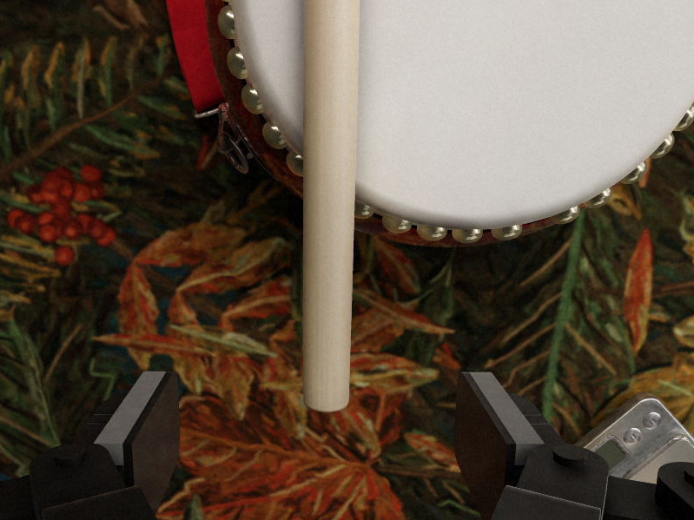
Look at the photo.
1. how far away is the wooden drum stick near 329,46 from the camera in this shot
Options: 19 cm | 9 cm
19 cm
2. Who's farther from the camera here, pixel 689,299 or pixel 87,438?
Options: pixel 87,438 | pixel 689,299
pixel 689,299
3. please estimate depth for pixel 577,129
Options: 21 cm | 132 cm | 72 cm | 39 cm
21 cm
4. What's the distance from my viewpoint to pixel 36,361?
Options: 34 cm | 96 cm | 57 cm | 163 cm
34 cm
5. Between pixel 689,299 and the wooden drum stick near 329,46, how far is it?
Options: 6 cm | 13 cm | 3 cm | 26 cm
26 cm
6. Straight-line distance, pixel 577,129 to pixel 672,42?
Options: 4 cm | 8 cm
4 cm
